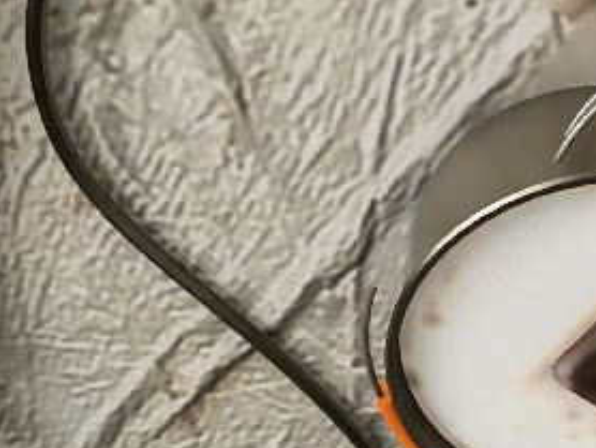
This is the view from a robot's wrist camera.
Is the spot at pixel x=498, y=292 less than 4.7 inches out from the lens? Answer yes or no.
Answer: no
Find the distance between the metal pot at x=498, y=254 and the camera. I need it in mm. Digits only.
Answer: 230
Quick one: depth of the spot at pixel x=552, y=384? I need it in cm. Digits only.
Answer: 25.2
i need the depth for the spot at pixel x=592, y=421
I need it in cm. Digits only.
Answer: 25.7
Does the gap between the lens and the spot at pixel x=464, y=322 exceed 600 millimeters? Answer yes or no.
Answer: no
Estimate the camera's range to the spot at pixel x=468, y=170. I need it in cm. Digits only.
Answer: 24.8
